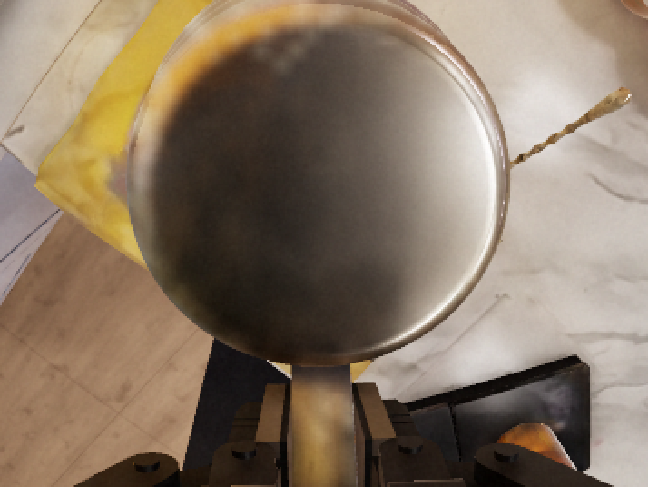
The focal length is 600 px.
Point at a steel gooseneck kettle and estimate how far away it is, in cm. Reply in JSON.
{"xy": [302, 157], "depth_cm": 12.1}
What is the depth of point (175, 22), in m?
0.377
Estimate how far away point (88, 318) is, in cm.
141.2
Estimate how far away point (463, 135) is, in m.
0.120
